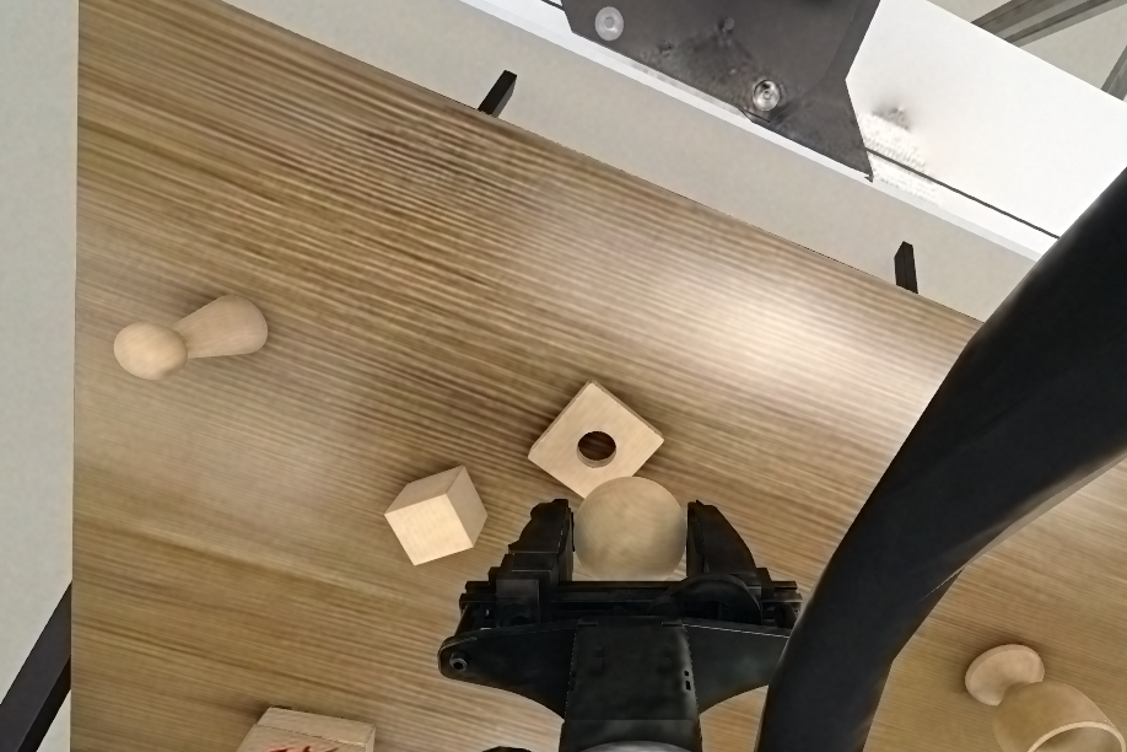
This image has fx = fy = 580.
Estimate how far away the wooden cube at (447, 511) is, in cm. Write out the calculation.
Actual size ~ 4.0 cm
Opposite edges: (396, 536), (478, 497)
Size in pixels = sqrt((478 - 396)**2 + (536 - 497)**2) = 91 px
Distance from the camera = focal length * actual size / size in pixels = 580 * 4.0 / 91 = 25.5 cm
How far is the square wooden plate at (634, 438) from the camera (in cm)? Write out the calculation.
Actual size ~ 4.8 cm
Opposite edges: (563, 483), (629, 406)
Size in pixels = sqrt((629 - 563)**2 + (483 - 406)**2) = 101 px
Distance from the camera = focal length * actual size / size in pixels = 580 * 4.8 / 101 = 27.6 cm
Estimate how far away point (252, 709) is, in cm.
33.6
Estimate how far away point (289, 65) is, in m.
0.215
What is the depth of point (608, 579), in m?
0.201
